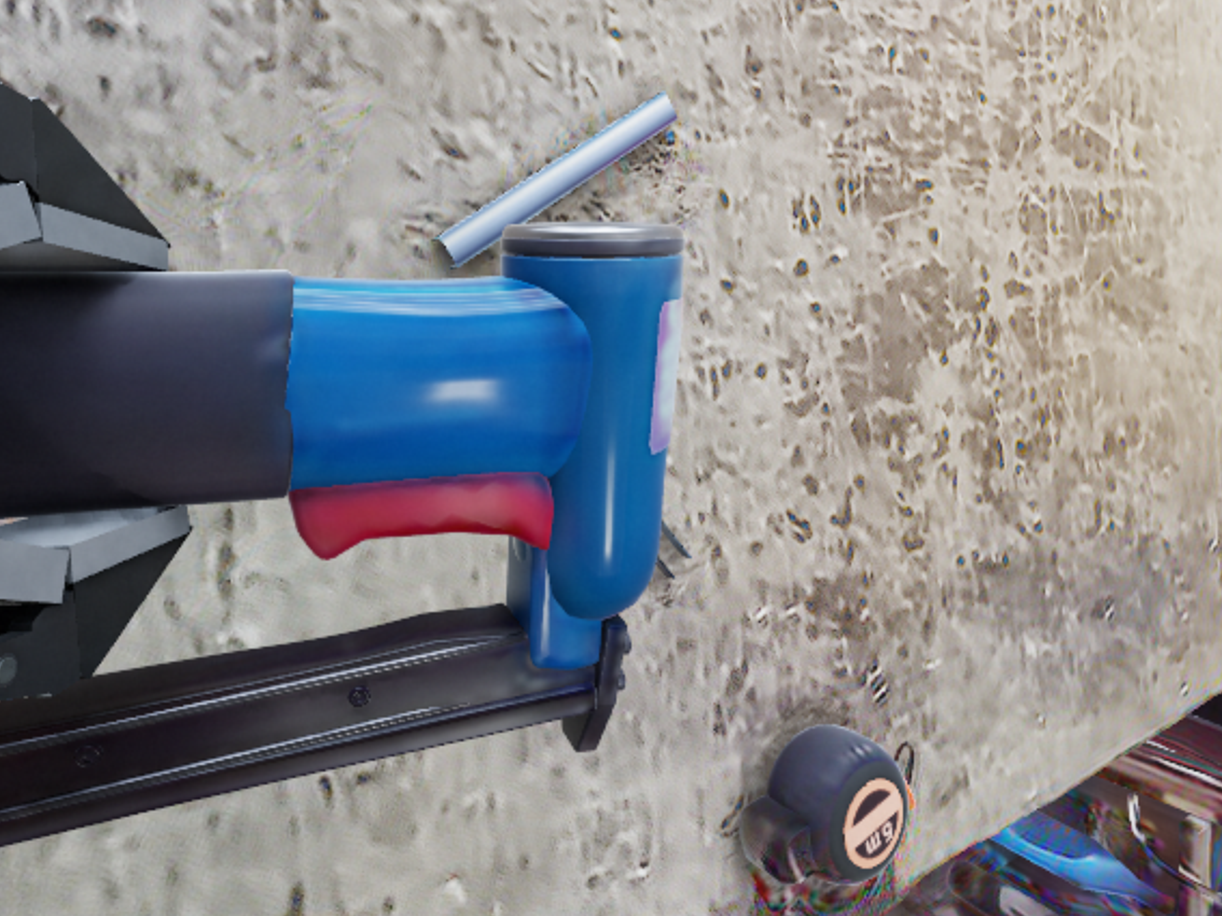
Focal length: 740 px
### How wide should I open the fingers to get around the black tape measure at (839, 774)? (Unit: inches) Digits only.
2.5

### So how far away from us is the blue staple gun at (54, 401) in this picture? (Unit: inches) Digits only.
5.1

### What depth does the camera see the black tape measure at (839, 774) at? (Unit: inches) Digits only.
13.0

